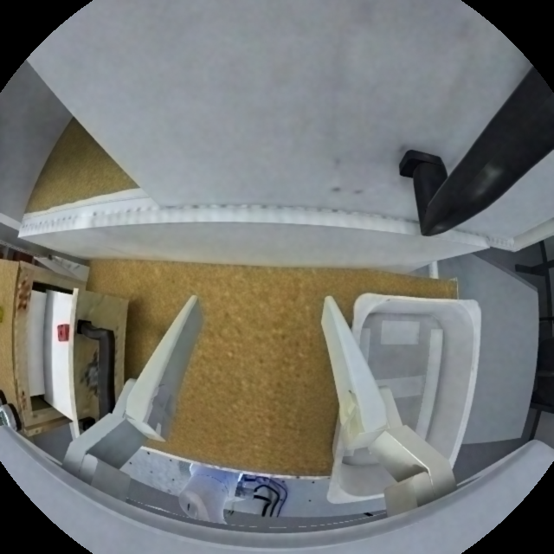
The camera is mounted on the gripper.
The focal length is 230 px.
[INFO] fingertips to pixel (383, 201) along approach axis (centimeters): 12.6
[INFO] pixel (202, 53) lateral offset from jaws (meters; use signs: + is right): -0.030
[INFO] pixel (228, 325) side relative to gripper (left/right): left
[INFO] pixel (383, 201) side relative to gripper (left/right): right
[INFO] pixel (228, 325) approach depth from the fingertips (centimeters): 25.0
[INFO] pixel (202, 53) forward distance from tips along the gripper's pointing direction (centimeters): 3.0
